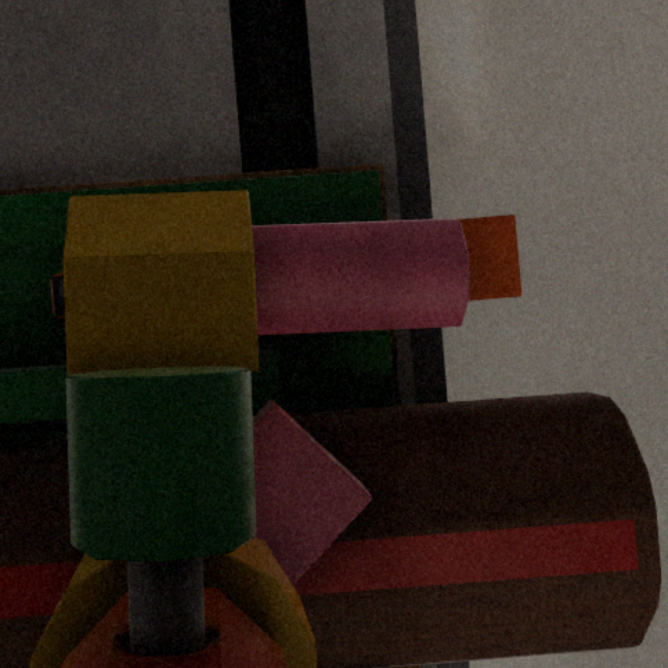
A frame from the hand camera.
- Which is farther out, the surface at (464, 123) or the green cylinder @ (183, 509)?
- the surface at (464, 123)
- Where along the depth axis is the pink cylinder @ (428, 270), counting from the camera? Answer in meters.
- 0.152 meters
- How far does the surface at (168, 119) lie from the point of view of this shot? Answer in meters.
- 0.220 meters
